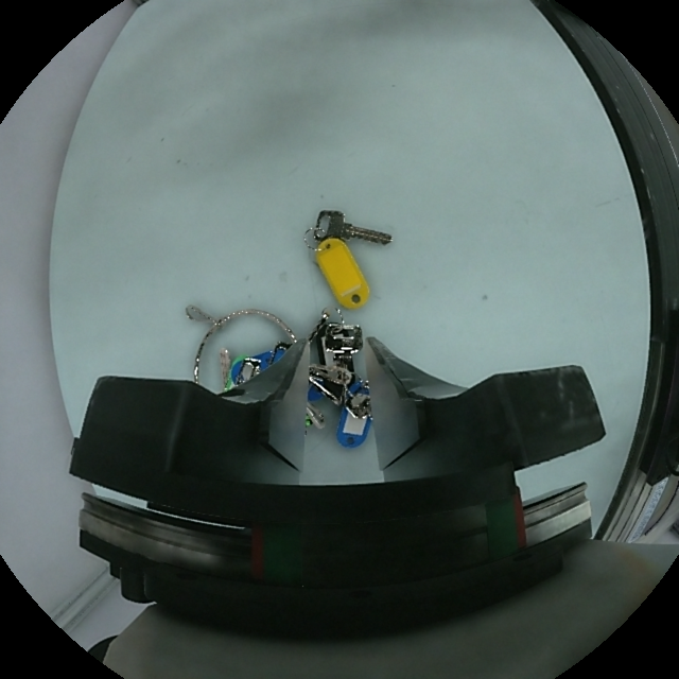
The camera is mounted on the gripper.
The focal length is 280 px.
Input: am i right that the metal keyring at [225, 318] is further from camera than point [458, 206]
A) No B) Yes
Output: B) Yes
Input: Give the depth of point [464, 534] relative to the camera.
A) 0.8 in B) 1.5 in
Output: A) 0.8 in
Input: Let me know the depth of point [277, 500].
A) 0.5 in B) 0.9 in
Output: B) 0.9 in
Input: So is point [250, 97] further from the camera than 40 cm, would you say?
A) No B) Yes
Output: A) No
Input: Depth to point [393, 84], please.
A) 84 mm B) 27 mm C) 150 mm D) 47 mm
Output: C) 150 mm
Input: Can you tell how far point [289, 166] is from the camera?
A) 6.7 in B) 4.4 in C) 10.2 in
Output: A) 6.7 in
